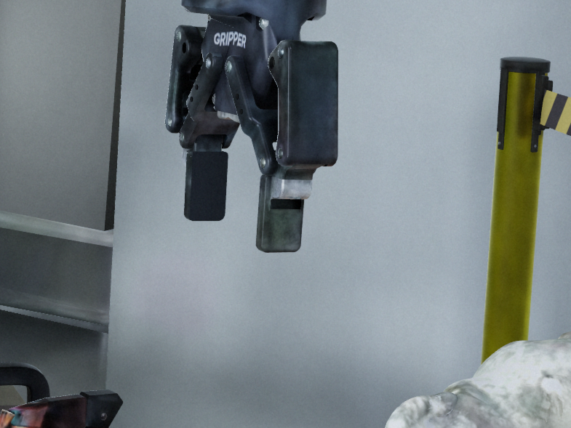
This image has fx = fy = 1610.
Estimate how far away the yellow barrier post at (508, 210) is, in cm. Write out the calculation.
Actual size ≈ 6.3 cm
Opposite edges: (491, 209), (537, 212)
Apparent size = √((537 - 491)² + (212 - 209)²) = 46 px
Depth = focal length × actual size / apparent size = 1610 × 6.3 / 46 = 220.5 cm
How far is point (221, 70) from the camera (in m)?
0.823
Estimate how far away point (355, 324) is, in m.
2.723
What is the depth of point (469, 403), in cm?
89.6
